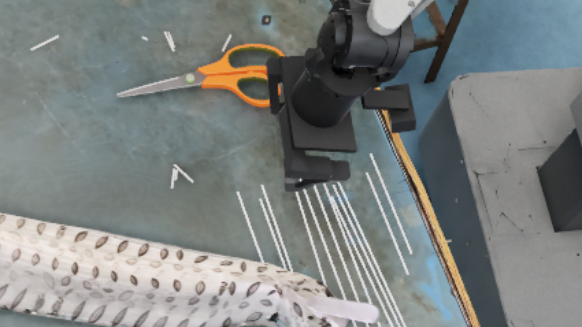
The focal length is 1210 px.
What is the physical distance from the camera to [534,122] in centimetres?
213.6

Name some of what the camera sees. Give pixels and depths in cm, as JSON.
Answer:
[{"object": "orange scissors", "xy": [218, 77], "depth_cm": 136.0}]

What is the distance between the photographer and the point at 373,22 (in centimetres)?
103.9

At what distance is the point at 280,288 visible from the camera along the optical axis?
4.009 ft

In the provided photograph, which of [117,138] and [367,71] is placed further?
[117,138]

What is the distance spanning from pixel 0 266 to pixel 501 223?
1055 mm

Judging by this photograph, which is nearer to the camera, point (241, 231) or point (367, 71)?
point (367, 71)

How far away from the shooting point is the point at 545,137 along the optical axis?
212.6cm

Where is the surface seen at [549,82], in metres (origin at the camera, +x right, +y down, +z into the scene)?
(0.462, -0.145, 2.180)

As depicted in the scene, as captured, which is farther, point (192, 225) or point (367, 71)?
point (192, 225)

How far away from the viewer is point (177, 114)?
4.399ft

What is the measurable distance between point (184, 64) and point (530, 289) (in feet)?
2.836

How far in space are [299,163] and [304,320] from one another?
0.559ft

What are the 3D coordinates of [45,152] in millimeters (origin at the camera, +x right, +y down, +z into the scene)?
(-264, -12, 1289)

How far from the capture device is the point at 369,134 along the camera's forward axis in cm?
137.8

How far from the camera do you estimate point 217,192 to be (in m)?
1.309

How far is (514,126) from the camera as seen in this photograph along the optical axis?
6.967ft

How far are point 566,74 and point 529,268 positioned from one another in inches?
15.57
